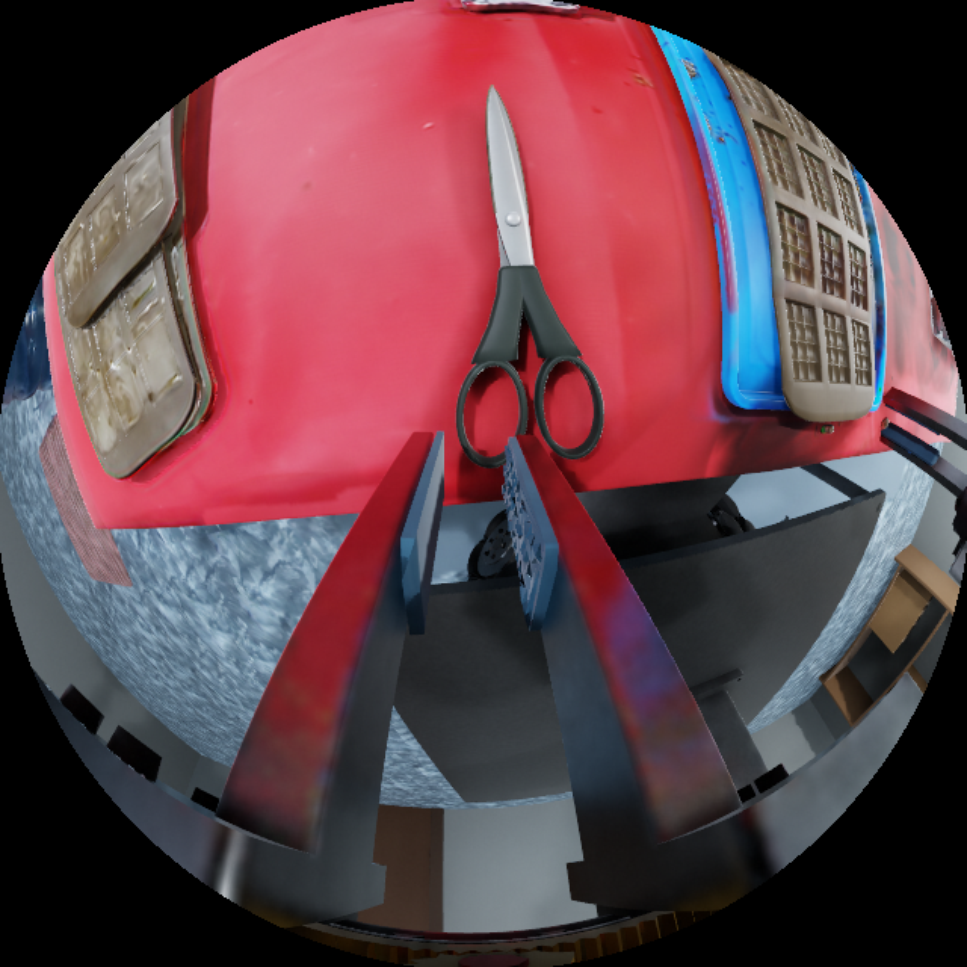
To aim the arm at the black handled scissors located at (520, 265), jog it 15 mm to the right and 60 mm up.
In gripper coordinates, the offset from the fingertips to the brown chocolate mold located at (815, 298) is 157 mm to the right, 78 mm up and 17 mm forward.
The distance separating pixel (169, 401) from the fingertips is 131 mm.
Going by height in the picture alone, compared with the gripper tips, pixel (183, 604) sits lower.
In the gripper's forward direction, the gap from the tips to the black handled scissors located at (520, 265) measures 19 mm.
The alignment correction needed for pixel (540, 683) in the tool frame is 49 mm to the right and 205 mm down.
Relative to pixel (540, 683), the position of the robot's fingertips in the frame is higher.
